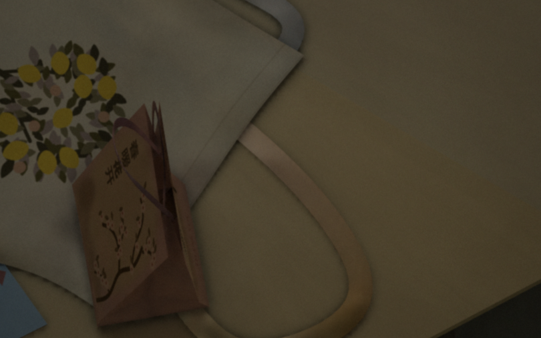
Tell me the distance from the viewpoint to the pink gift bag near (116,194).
Depth: 1.44 m.
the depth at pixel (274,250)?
I'd estimate 1.56 m.
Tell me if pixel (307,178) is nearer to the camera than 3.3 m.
yep
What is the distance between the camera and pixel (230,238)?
Close to 1.56 m.
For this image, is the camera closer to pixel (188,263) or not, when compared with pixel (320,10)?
yep
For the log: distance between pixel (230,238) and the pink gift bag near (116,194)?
Just about 0.17 m.
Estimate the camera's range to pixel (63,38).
Its depth is about 1.62 m.
